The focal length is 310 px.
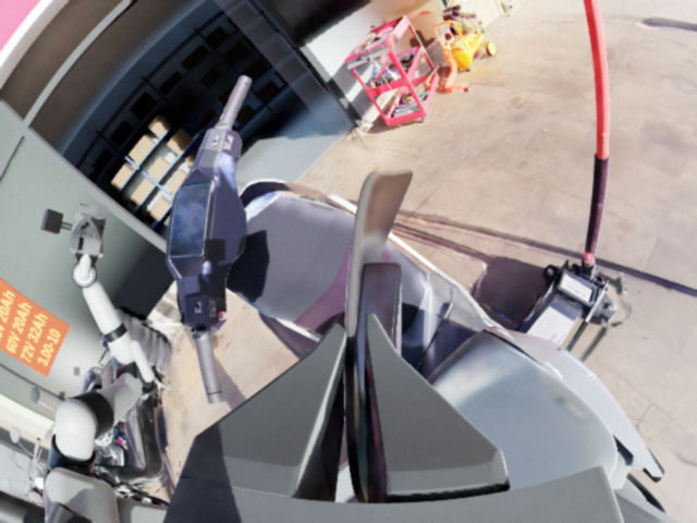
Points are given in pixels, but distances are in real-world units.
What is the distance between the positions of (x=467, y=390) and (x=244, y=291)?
0.586 meters

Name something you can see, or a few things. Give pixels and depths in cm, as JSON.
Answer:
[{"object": "floor jack", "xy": [549, 313], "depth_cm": 91.1}, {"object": "scooter handlebar", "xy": [211, 187], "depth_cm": 58.9}]

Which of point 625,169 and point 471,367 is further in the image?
point 625,169

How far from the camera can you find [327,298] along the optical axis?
87.2 centimetres

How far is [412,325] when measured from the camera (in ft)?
3.282

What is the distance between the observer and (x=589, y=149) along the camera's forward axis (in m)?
1.256

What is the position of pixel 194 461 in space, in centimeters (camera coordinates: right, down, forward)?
(-2.4, 3.1, 3.7)

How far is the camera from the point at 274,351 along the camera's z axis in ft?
5.809

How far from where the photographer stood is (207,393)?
0.500m

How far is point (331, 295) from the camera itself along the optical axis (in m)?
0.870

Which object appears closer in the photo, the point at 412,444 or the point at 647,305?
the point at 412,444

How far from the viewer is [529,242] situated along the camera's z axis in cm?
123.8

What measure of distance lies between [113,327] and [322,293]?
1.822ft

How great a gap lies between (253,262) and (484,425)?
1.973ft

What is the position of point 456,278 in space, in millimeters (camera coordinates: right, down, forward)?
(492, 77, 1368)

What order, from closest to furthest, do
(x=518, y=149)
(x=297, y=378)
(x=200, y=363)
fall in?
(x=297, y=378) < (x=200, y=363) < (x=518, y=149)

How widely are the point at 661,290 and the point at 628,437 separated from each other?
3.009 feet

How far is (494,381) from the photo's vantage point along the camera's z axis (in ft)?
1.280
